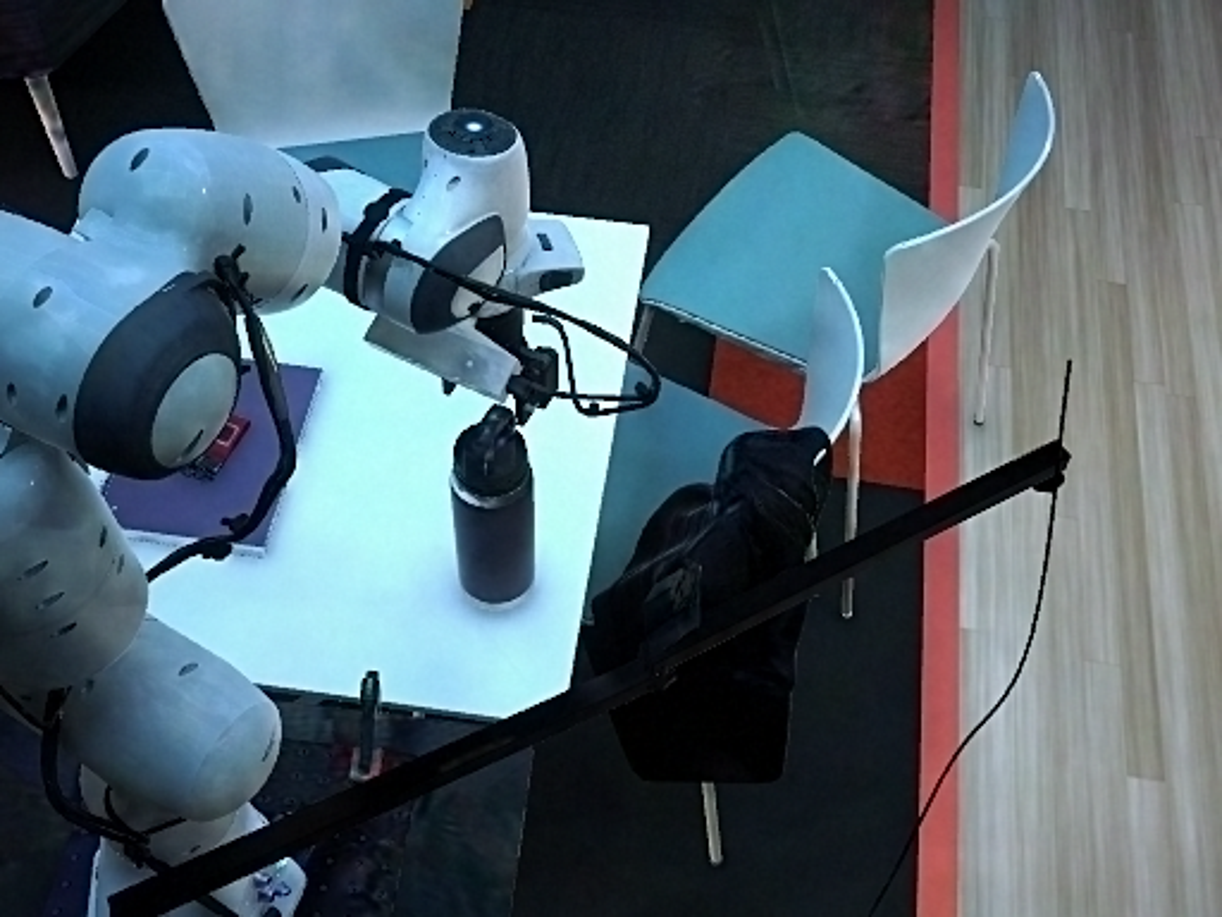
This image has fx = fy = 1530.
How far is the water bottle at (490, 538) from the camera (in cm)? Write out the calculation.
Physical size ≈ 8.2 cm
Opposite edges: (456, 540), (534, 537)
Size in pixels = √((534 − 456)² + (540 − 537)²) = 78 px
Distance = focal length × physical size ÷ size in pixels = 1530 × 8.2 ÷ 78 = 160.8 cm
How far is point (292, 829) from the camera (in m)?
1.08
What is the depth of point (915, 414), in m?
2.84
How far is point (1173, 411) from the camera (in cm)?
286.8
